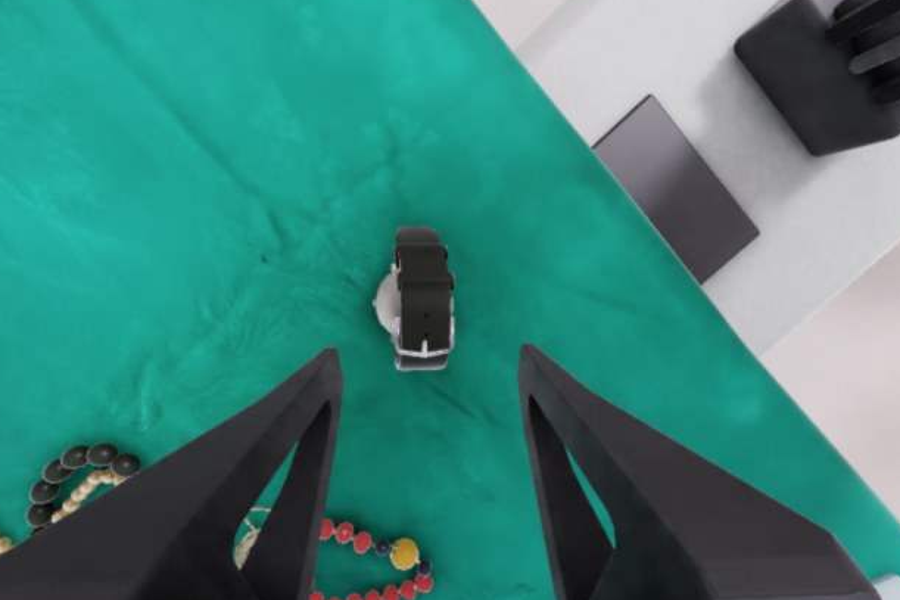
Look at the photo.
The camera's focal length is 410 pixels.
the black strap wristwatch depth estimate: 0.143 m
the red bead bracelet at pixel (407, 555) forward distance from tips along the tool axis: 0.014 m
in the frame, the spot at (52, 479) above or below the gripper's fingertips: below
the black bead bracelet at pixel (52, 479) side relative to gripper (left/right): left
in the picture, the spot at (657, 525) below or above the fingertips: below
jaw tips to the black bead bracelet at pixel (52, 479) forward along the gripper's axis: 0.038 m
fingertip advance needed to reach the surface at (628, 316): 0.080 m
